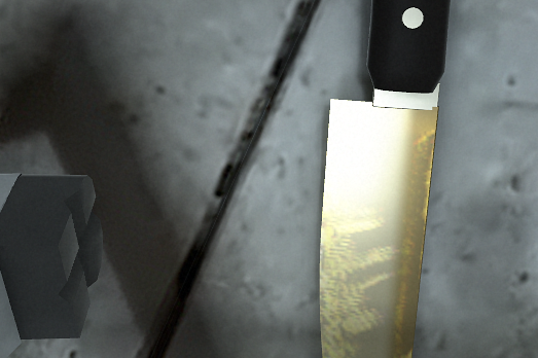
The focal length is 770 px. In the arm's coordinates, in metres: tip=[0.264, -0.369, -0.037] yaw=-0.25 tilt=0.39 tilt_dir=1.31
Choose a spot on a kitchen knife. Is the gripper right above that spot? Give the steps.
Kitchen knife: pixel (383, 149)
Spot straight below the gripper: (337, 141)
Gap right in the image ≈ 0.010 m
Gap up in the image ≈ -0.002 m
Image right, in the arm's axes = (cos(yaw), sin(yaw)) = (cos(-0.25), sin(-0.25)) = (0.969, -0.247)
Image up, in the arm's axes = (-sin(yaw), cos(yaw)) = (0.247, 0.969)
Move = gap right × image right + gap up × image up = 0.010 × (0.969, -0.247) + (-0.002) × (0.247, 0.969) = (0.009, -0.004) m
New position = tip + move = (0.264, -0.369) + (0.009, -0.004) = (0.273, -0.373) m
Distance to move = √(0.009² + (-0.004)²) = 0.010 m
Lined up (within 0.02 m)? 0.010 < 0.02, so yes
